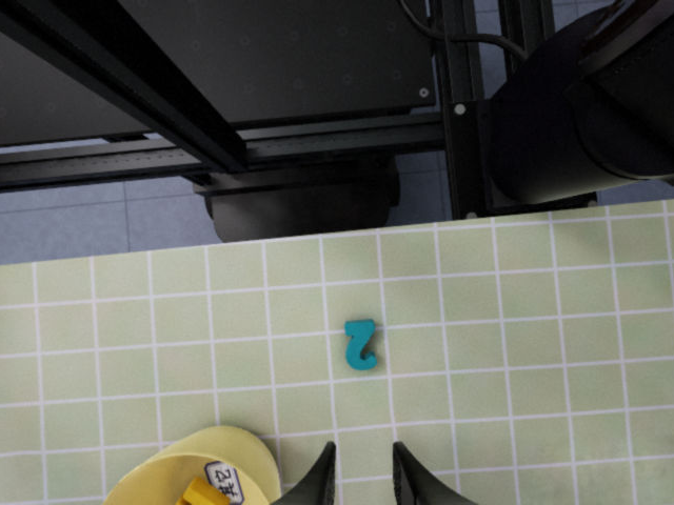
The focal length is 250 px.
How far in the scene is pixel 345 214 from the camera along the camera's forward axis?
2.511 feet

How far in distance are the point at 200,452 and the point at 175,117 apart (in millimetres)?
210

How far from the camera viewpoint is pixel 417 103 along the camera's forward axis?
25.0cm

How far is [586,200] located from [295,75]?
296 mm

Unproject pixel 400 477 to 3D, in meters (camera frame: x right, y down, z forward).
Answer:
(0.032, 0.109, 0.122)

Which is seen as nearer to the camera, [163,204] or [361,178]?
[361,178]

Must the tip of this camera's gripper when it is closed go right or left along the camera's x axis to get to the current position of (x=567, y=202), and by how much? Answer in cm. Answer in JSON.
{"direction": "right", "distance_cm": 17.6}

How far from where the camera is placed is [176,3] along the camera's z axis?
0.878ft

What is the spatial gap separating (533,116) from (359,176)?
22.74 inches

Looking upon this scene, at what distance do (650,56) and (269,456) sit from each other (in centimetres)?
29.9

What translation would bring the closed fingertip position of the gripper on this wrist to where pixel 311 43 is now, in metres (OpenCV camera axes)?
(-0.041, -0.332, 0.115)

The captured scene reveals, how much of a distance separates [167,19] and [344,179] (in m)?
0.50

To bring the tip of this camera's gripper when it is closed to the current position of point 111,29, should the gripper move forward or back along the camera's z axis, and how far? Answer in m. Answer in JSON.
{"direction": "back", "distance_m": 0.019}

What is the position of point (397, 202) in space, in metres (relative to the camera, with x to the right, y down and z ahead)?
(0.214, -0.176, 0.851)

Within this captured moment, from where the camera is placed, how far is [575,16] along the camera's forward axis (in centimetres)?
91.8

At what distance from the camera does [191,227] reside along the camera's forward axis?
997 mm

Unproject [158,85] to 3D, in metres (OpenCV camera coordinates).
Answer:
(-0.096, -0.092, 0.144)

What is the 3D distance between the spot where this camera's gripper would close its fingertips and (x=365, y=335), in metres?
0.07

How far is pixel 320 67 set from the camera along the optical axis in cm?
25.7

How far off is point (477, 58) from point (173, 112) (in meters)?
0.26

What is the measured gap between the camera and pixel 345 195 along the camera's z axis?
0.77m

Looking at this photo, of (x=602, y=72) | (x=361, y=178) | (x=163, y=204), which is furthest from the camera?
(x=163, y=204)

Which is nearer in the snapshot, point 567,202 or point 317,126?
point 567,202

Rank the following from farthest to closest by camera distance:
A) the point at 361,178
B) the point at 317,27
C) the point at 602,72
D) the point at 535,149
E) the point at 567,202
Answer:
the point at 361,178 → the point at 317,27 → the point at 567,202 → the point at 535,149 → the point at 602,72

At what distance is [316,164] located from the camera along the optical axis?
2.309 feet

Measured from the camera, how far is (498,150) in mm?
187

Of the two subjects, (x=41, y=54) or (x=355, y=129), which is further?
(x=355, y=129)
